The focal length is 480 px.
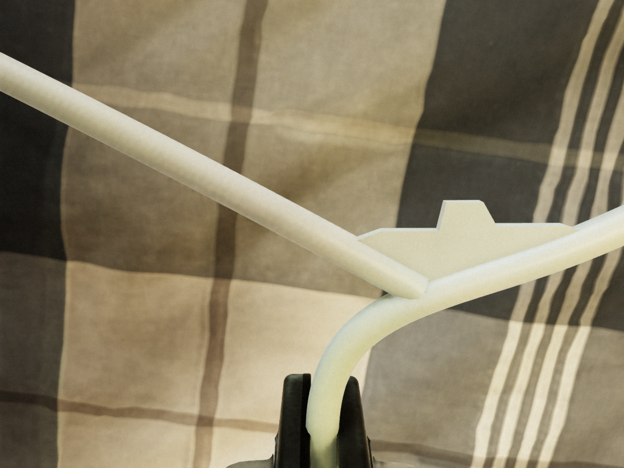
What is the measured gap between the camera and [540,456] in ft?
0.790

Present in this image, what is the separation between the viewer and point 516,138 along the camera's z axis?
0.212 metres

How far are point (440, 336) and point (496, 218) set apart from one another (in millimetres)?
61

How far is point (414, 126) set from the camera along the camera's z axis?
208mm

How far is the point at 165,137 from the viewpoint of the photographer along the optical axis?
0.091m

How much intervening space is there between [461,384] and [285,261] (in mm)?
103

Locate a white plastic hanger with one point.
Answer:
[385,256]

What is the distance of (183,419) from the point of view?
239mm

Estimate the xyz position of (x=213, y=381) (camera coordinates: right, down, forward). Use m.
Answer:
(-0.049, 0.073, 0.237)

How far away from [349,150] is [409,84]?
0.037m

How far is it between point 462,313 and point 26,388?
214 millimetres

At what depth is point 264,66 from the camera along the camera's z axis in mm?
204

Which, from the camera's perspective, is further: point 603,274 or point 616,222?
point 603,274

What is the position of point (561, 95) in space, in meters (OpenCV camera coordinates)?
(0.107, -0.059, 0.205)

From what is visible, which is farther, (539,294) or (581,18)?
(539,294)

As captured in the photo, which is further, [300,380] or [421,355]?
[421,355]

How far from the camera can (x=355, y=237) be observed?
9.2 centimetres

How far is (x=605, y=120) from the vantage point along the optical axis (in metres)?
0.207
